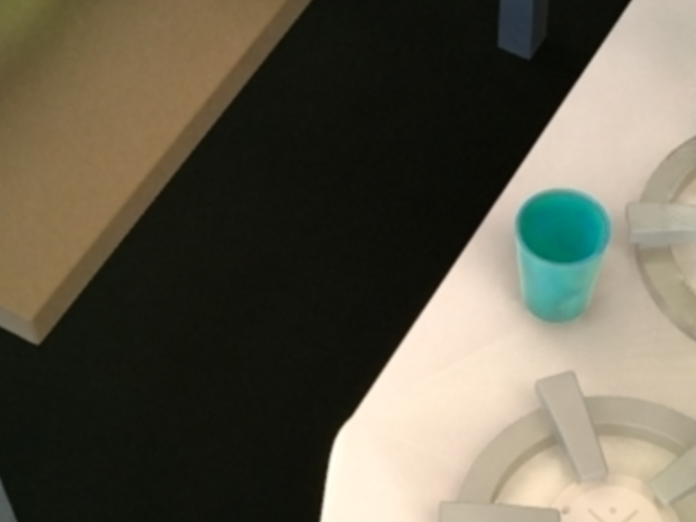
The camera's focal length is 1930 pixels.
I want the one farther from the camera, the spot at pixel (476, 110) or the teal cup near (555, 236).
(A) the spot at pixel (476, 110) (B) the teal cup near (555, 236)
(A) the spot at pixel (476, 110)
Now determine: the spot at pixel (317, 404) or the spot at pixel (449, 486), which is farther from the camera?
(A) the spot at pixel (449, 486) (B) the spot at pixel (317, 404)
(B) the spot at pixel (317, 404)
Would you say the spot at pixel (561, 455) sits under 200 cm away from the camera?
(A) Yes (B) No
(A) Yes
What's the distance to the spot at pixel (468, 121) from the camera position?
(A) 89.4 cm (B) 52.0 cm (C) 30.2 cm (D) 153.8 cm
(D) 153.8 cm
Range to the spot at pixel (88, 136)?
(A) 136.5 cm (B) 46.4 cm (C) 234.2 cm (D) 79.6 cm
(D) 79.6 cm
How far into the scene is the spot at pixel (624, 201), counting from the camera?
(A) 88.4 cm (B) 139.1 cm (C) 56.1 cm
(A) 88.4 cm
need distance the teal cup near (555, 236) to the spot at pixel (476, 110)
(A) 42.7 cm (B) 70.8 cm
(B) 70.8 cm
